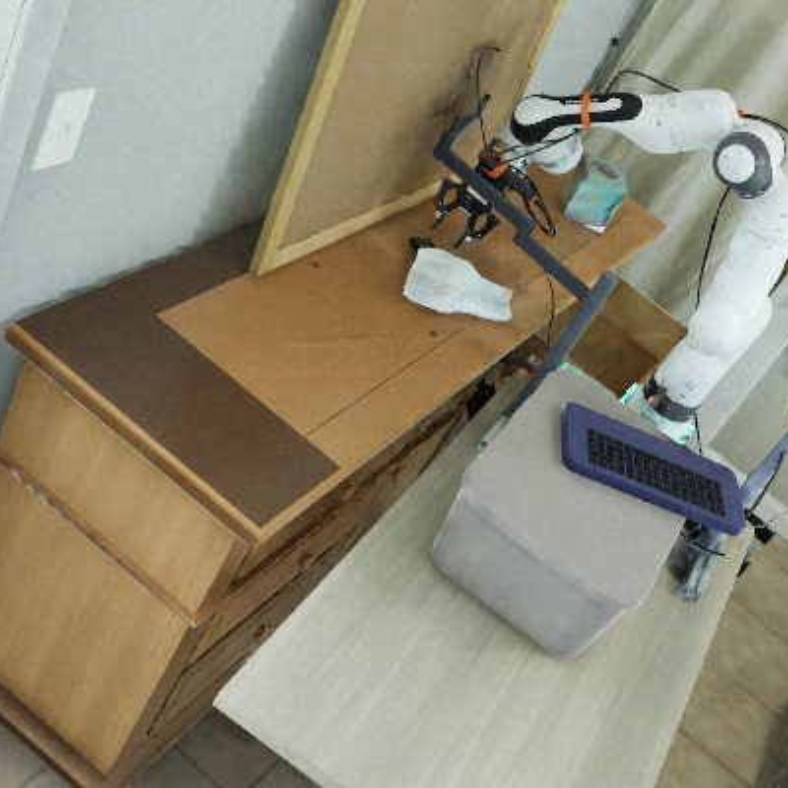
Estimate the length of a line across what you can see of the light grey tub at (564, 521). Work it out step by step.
True size ≈ 35.5 cm
Edge pixels: (482, 451), (655, 577)
Apparent size = √((655 − 482)² + (577 − 451)²) = 214 px
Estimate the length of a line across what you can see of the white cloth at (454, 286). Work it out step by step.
True size ≈ 22.0 cm
Edge pixels: (409, 268), (509, 308)
Apparent size = √((509 − 409)² + (308 − 268)²) = 108 px
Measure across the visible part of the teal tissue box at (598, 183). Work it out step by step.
True size ≈ 16.5 cm
Edge pixels: (576, 220), (610, 163)
Apparent size = √((610 − 576)² + (220 − 163)²) = 66 px
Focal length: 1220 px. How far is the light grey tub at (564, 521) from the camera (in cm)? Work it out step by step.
Distance = focal length × true size ÷ apparent size = 1220 × 35.5 ÷ 214 = 202.4 cm
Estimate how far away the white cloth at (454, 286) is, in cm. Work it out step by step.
Distance = focal length × true size ÷ apparent size = 1220 × 22.0 ÷ 108 = 248.5 cm
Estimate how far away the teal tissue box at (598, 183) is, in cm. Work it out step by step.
Distance = focal length × true size ÷ apparent size = 1220 × 16.5 ÷ 66 = 305.0 cm
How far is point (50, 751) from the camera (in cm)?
219.8
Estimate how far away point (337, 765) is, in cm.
167.0
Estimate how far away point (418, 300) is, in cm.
235.2
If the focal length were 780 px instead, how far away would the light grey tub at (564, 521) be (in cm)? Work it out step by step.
Distance = focal length × true size ÷ apparent size = 780 × 35.5 ÷ 214 = 129.4 cm
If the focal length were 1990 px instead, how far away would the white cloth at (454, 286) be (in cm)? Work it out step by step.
Distance = focal length × true size ÷ apparent size = 1990 × 22.0 ÷ 108 = 405.4 cm
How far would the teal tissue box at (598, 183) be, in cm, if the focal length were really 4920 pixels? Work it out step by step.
Distance = focal length × true size ÷ apparent size = 4920 × 16.5 ÷ 66 = 1230.0 cm
